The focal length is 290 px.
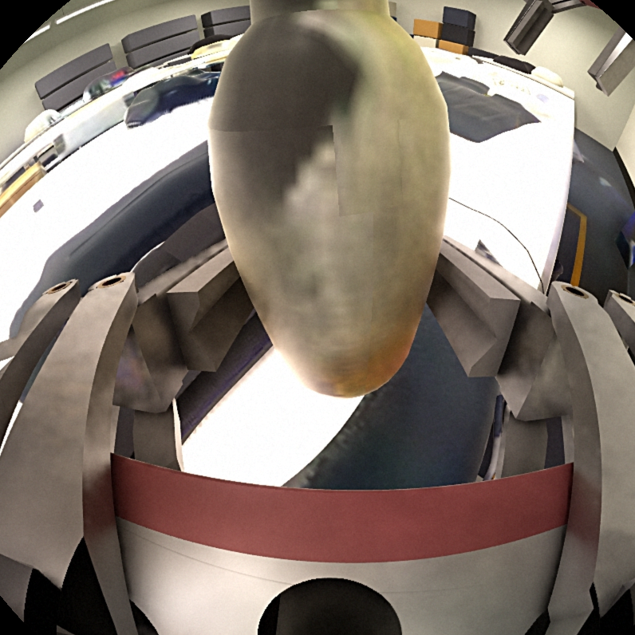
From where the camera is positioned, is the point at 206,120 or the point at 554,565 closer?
the point at 554,565

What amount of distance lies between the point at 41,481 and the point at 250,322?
18.9 cm

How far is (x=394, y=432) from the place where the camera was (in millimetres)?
154

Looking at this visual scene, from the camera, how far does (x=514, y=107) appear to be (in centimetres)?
57.2

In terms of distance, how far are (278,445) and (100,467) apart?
17.6 cm

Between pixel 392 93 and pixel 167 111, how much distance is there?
3.190 ft

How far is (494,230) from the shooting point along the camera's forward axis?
0.276m

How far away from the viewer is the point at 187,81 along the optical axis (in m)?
0.616

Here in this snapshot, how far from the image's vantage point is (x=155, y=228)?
262mm

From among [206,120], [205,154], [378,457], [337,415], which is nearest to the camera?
[378,457]

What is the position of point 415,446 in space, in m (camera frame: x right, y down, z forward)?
(0.056, 0.074, 0.150)

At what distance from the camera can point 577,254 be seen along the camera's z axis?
1259 mm

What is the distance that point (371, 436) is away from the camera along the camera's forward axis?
153 millimetres

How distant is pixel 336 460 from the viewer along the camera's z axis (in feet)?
0.489

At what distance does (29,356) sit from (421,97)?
0.228ft

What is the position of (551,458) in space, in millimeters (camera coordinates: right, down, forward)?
(851, 503, 723)

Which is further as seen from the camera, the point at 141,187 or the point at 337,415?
the point at 141,187
